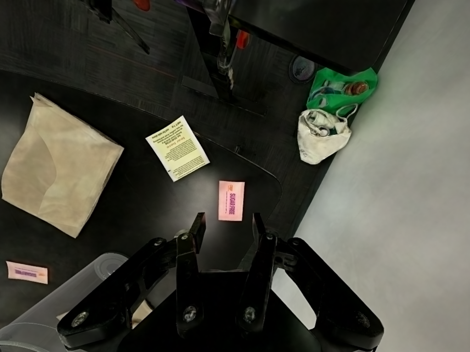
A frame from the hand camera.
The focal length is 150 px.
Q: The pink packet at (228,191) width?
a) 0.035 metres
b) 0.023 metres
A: a) 0.035 metres
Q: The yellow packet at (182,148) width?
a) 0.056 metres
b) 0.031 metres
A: a) 0.056 metres
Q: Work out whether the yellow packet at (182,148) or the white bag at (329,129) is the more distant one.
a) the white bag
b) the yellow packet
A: a) the white bag
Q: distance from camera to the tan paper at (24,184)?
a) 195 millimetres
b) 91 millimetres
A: a) 195 millimetres
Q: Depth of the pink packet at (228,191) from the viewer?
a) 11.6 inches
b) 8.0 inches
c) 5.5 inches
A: b) 8.0 inches
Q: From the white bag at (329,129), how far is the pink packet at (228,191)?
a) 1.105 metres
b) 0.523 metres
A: a) 1.105 metres
